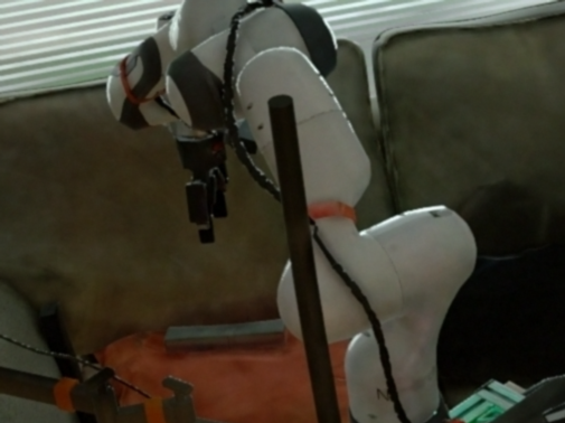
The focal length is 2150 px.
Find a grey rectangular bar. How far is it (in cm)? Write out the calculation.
Position in the image: (227, 335)
Edge pixels: (164, 341), (287, 332)
Size in pixels = sqrt((287 - 164)**2 + (341 - 332)**2) = 123 px
Physical size ~ 19.3 cm
Depth = focal length * physical size / size in pixels = 2150 * 19.3 / 123 = 337.4 cm
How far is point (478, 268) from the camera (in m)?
3.495
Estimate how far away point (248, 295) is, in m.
3.504
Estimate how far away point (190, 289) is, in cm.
348.1
